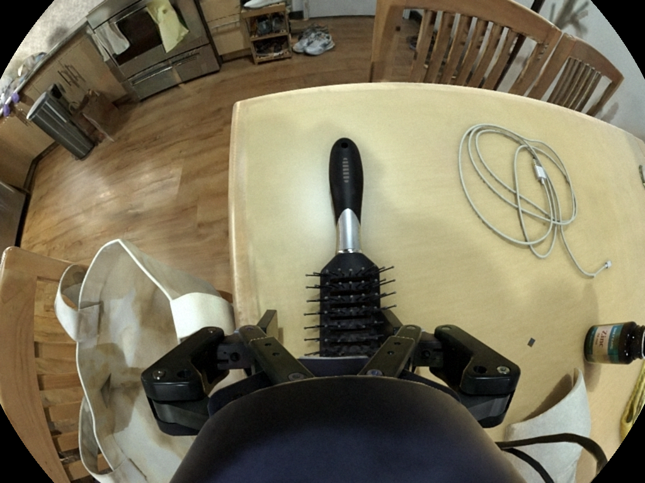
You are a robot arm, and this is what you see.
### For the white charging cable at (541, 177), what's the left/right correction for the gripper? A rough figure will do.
Right: 26 centimetres.

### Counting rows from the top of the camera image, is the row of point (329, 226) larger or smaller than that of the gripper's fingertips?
Smaller.

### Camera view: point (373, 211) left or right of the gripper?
Right.

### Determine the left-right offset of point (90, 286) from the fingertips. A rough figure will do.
Left: 25 centimetres.

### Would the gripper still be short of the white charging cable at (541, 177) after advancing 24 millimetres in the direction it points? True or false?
True.

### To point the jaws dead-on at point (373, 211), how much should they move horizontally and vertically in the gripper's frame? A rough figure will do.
Right: 4 centimetres and up: 8 centimetres.

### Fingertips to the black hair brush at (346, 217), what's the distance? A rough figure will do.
8 centimetres.

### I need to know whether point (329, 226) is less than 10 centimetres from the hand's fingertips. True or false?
True.

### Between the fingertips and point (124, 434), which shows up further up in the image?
The fingertips.

